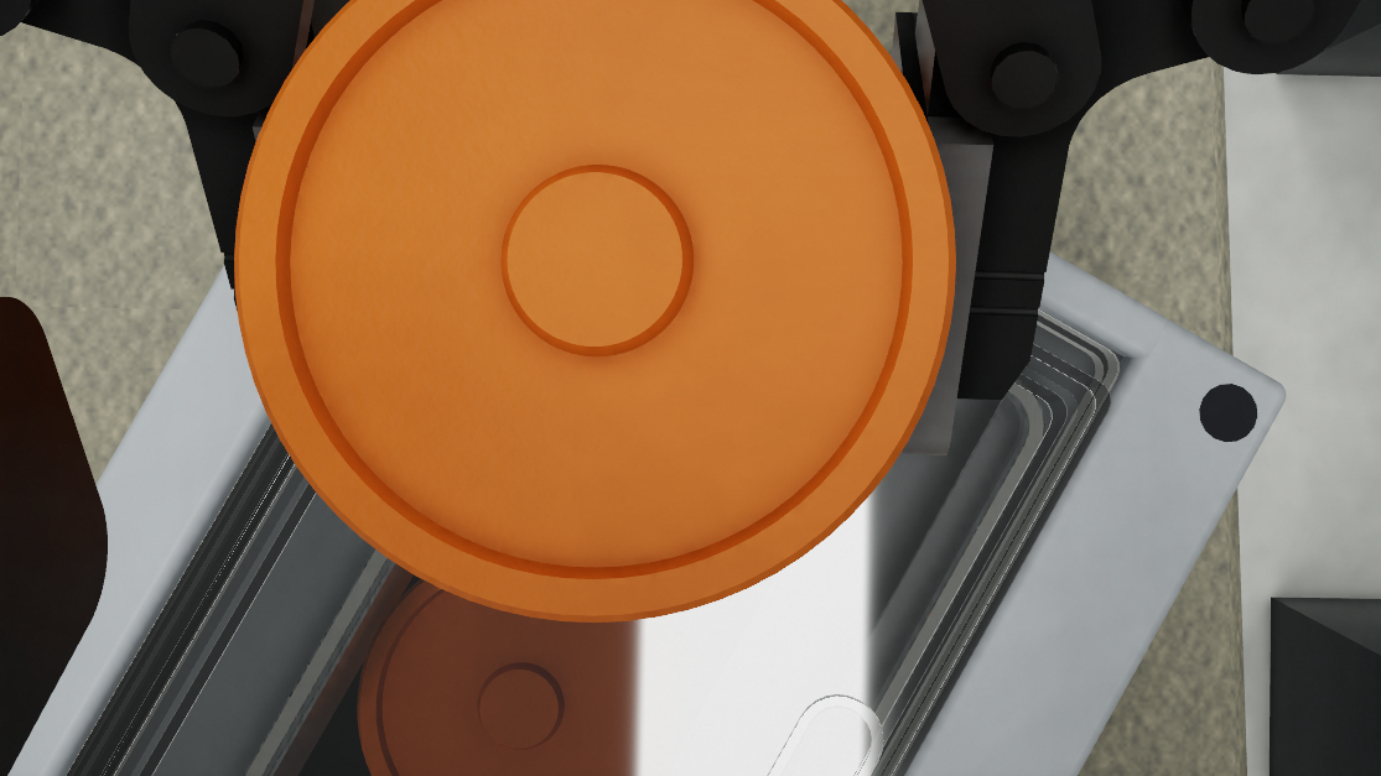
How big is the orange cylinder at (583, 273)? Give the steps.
Actual size: about 4.8 cm
Edges: (339, 518), (849, 8)
Apparent size = sqrt((849 - 339)^2 + (518 - 8)^2) = 721 px
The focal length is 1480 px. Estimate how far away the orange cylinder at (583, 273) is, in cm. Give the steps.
Depth = focal length * actual size / apparent size = 1480 * 4.8 / 721 = 9.9 cm
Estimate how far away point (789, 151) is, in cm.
10.0
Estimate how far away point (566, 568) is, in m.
0.099
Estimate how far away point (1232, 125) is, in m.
1.024
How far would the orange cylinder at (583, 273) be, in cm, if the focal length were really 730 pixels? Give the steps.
Depth = focal length * actual size / apparent size = 730 * 4.8 / 721 = 4.9 cm
